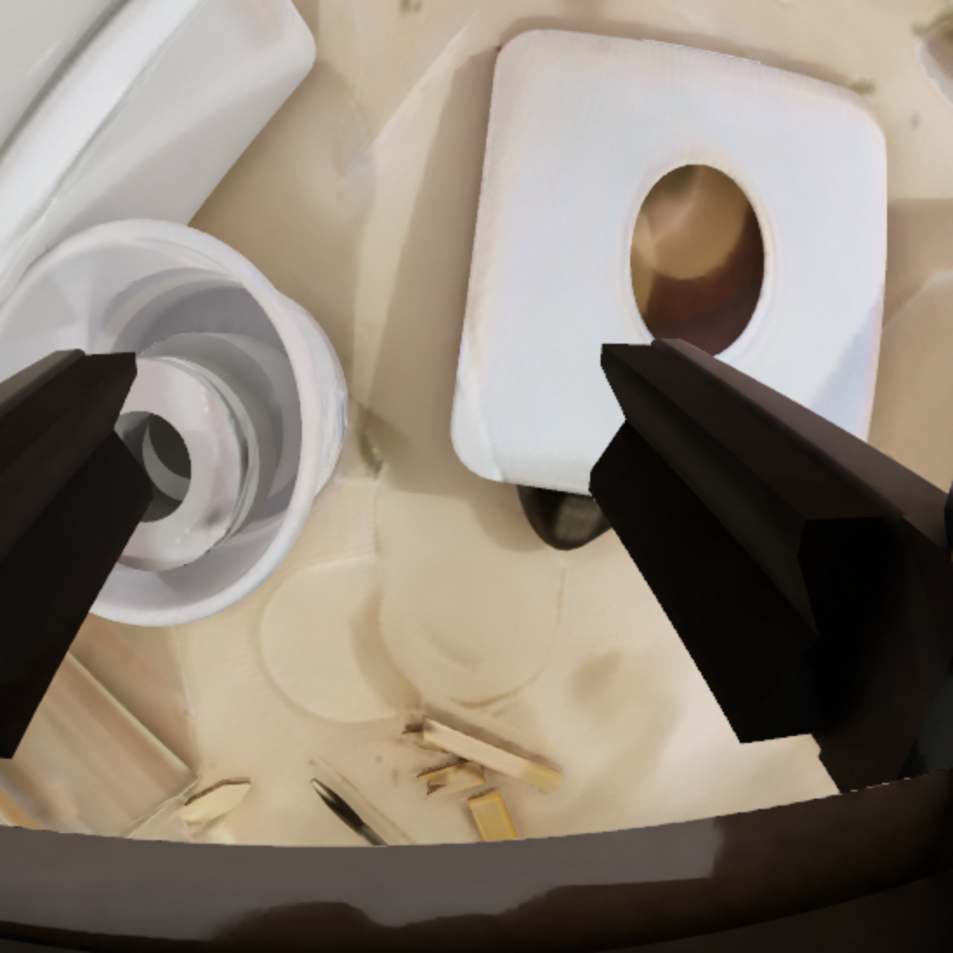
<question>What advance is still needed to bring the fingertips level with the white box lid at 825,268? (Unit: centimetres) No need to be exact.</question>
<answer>About 8 cm along the axis.</answer>
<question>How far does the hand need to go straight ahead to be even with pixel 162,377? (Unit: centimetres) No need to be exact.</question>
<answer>7 cm.</answer>
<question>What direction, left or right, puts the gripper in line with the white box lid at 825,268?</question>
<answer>From what I can see, right.</answer>
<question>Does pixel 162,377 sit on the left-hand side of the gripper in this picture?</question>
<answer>Yes</answer>
